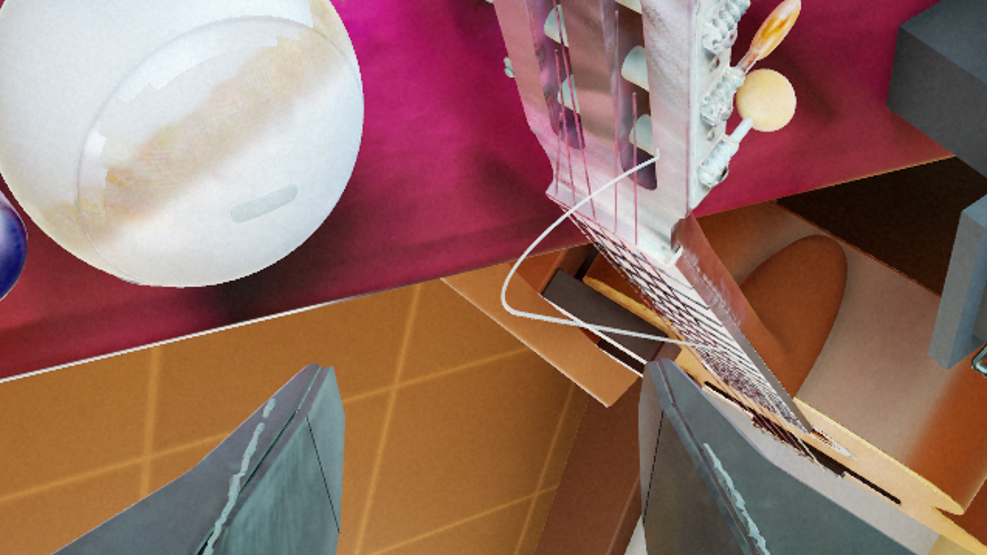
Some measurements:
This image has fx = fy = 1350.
Please say whether the white sphere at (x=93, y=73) lies to the right of the robot's hand. (yes/no)
no
Is the target, the point at (x=657, y=104), left or right of where the fingers are?
right
How much reach is still needed along the approach axis to get level with the point at (x=87, y=112)?
approximately 159 millimetres
does the gripper need to shift right to line up with the point at (x=87, y=112)
(yes/no)
no
